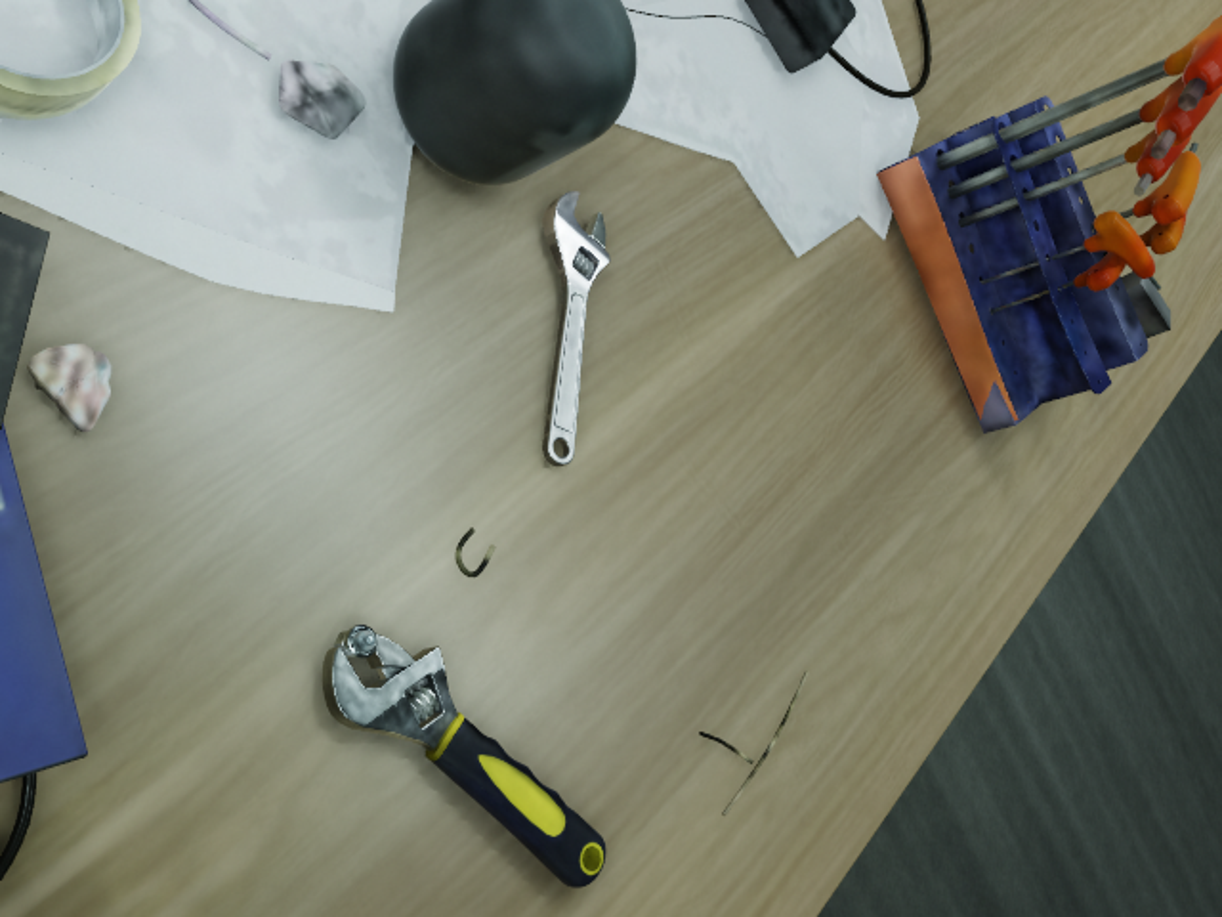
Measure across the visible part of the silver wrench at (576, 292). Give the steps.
True span ≈ 13.4 cm
Edges: (576, 191), (576, 437)
Span in the image = 437 - 191 = 246 px
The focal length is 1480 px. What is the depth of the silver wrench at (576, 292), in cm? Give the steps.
Distance = focal length · true span / span in the image = 1480 · 13.4 / 246 = 80.6 cm
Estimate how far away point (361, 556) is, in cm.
65.2
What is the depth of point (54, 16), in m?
0.608
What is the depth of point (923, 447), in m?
0.967
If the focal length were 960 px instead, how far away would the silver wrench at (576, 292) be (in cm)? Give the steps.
Distance = focal length · true span / span in the image = 960 · 13.4 / 246 = 52.3 cm
